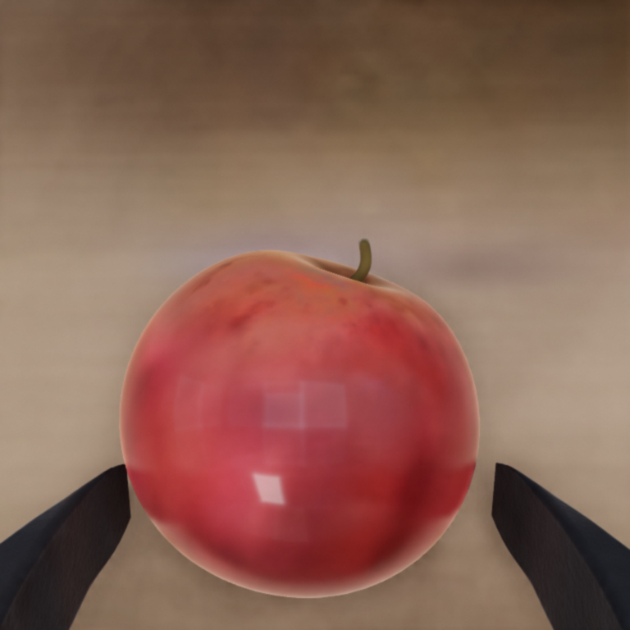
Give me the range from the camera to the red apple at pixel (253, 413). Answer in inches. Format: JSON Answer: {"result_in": 5.2}
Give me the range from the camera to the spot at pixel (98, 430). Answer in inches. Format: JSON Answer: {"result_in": 8.4}
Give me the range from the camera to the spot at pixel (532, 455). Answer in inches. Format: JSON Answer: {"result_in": 8.3}
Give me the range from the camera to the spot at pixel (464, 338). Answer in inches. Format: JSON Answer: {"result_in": 8.5}
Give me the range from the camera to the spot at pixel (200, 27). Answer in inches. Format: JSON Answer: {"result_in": 9.2}
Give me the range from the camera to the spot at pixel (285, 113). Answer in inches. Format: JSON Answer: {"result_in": 9.0}
